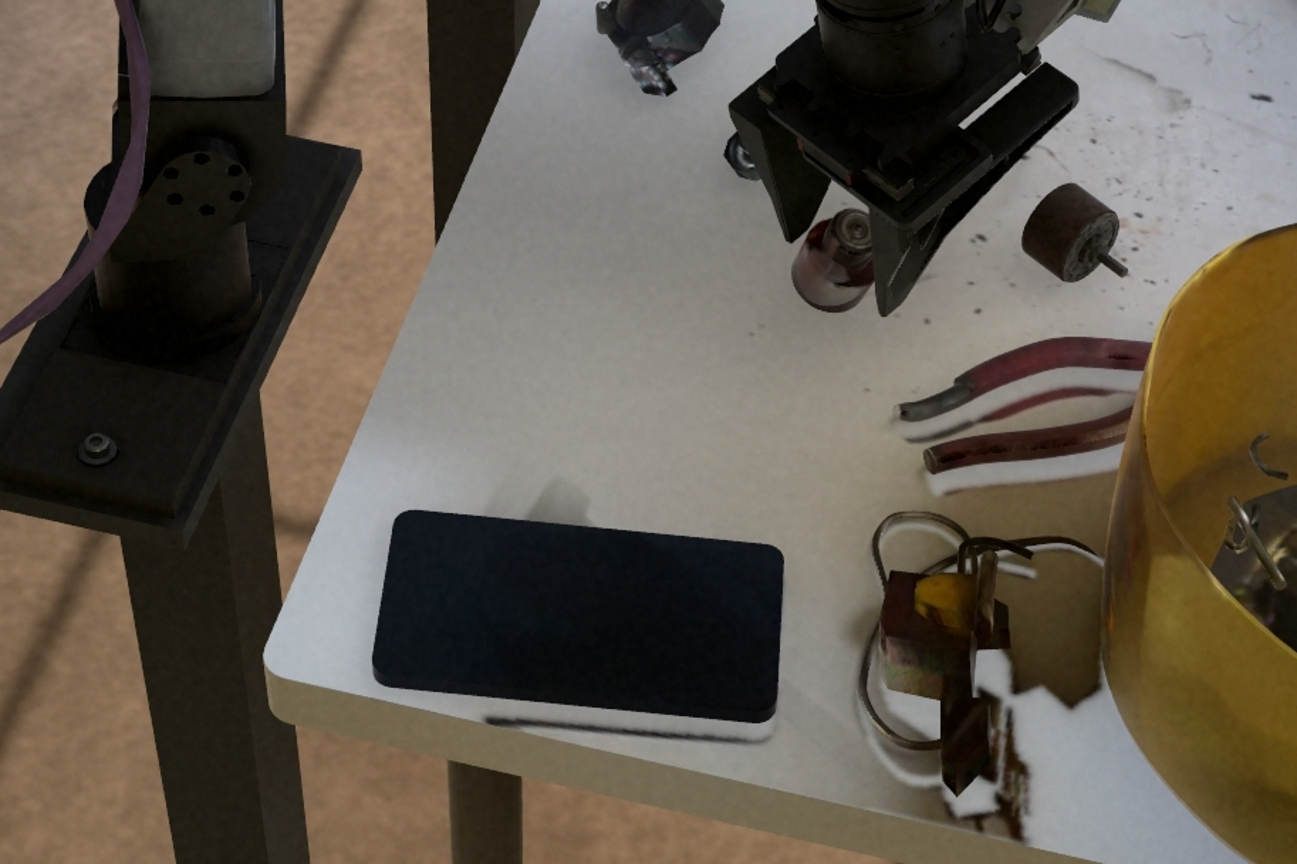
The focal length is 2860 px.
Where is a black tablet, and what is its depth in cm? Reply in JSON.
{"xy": [530, 634], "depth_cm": 109.7}
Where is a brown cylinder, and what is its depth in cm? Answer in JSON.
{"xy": [1064, 216], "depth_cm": 121.8}
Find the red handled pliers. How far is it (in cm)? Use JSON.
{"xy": [1120, 354], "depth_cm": 119.8}
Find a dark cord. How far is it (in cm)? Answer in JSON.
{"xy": [963, 547], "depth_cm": 113.3}
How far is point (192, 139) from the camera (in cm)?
107.4
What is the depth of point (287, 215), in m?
1.219
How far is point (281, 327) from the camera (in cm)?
119.7
